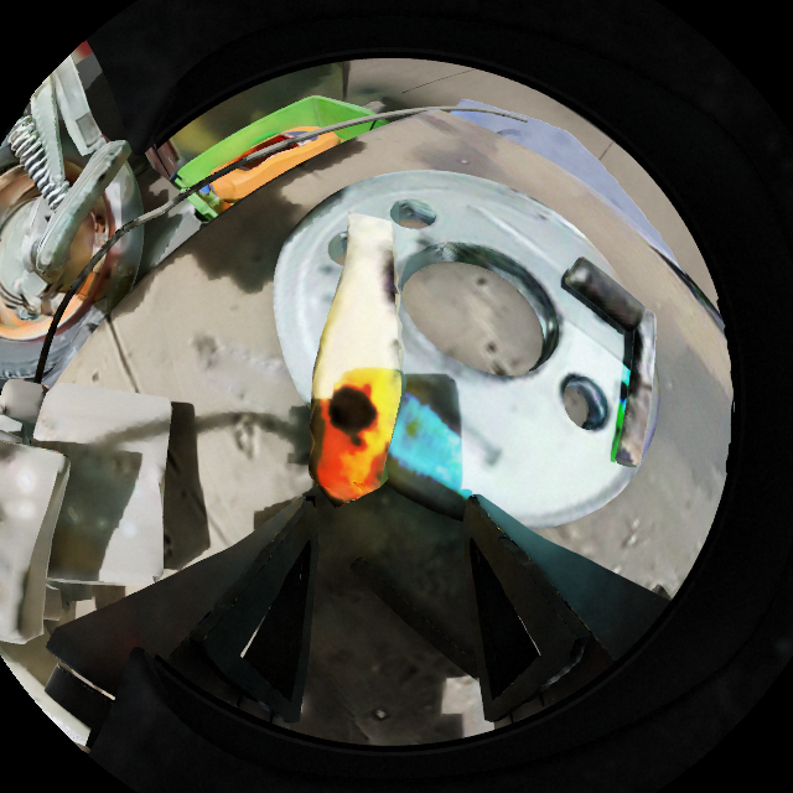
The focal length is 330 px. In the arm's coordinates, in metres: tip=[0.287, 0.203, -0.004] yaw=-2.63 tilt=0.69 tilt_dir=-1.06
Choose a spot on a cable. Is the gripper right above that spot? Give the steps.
Cable: pixel (70, 296)
Where the gripper would land: (390, 507)
Error right in the picture: about -0.253 m
Error up in the picture: about 0.128 m
Picture right, in the arm's axes = (cos(yaw), sin(yaw)) = (cos(-2.63), sin(-2.63)) = (-0.872, -0.490)
Picture up, in the arm's axes = (-sin(yaw), cos(yaw)) = (0.490, -0.872)
Move = error right * picture right + error up * picture up = -0.253 * (-0.872, -0.490) + 0.128 * (0.490, -0.872) = (0.283, 0.012) m
New position = tip + move = (0.287, 0.203) + (0.283, 0.012) = (0.570, 0.215) m
Length of the move = sqrt(0.283^2 + 0.012^2) = 0.283 m
Lined up (within 0.02 m)? 0.283 >= 0.02, so no
